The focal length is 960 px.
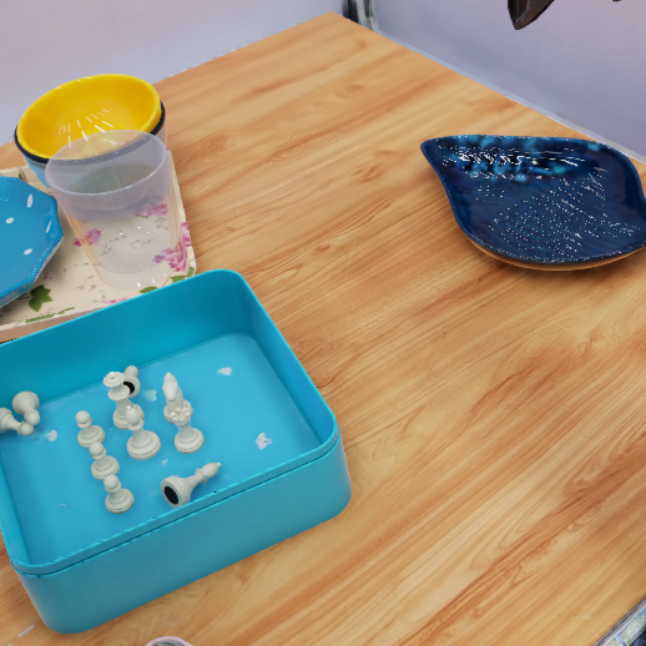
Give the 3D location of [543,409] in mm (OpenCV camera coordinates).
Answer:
(141, 55, 599)

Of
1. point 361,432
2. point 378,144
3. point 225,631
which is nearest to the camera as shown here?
point 225,631

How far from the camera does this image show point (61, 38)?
3.128ft

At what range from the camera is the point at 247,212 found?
31.55 inches

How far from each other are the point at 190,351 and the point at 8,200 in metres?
0.25

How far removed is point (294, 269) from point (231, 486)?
0.26m

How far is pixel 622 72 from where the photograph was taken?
852mm

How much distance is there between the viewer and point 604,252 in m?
0.70

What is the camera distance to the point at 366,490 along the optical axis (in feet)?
1.87

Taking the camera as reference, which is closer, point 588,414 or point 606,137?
point 588,414

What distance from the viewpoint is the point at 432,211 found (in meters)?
0.77

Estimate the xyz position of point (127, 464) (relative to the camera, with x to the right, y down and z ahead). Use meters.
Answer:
(-0.119, 0.088, 0.605)

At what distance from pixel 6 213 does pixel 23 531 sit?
1.057ft

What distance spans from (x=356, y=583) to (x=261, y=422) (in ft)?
0.45

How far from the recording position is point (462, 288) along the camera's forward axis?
0.70 metres

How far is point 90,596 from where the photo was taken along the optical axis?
1.667 ft

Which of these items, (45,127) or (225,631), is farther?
(45,127)
